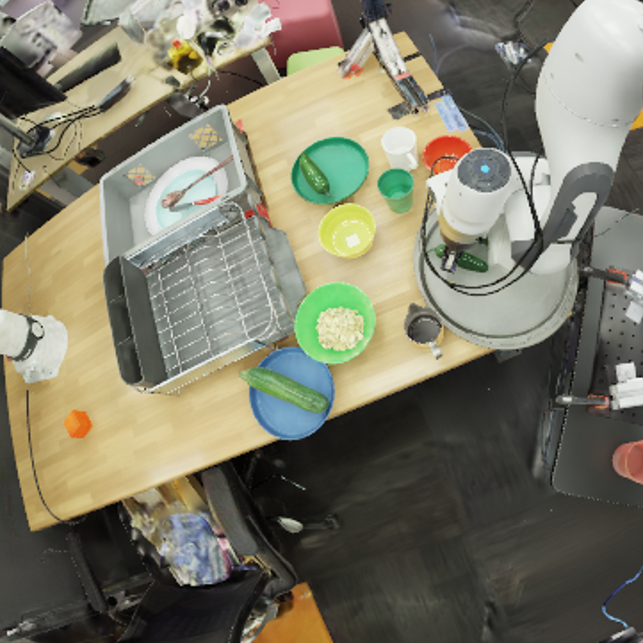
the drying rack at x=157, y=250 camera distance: 40.0 inches
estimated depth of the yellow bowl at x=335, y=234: 38.9 inches
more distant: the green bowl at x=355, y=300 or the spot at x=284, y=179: the spot at x=284, y=179
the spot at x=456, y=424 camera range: 60.0 inches
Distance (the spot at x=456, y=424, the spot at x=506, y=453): 8.1 inches
